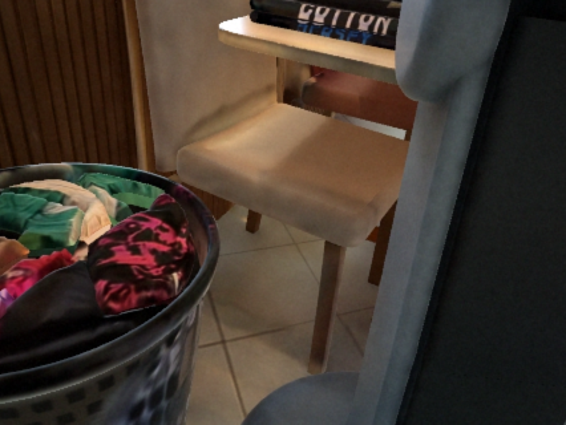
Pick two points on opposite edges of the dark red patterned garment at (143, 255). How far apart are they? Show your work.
True size ~ 13.4 cm
Edges: (87, 272), (193, 240)
Apparent size = sqrt((193 - 87)**2 + (272 - 240)**2) = 111 px
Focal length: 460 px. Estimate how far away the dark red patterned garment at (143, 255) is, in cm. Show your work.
Depth = focal length * true size / apparent size = 460 * 13.4 / 111 = 55.5 cm
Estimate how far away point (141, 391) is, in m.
0.542
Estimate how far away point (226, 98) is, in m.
1.072
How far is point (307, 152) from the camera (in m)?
1.049
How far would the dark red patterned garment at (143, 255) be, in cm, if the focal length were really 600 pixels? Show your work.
Depth = focal length * true size / apparent size = 600 * 13.4 / 111 = 72.4 cm
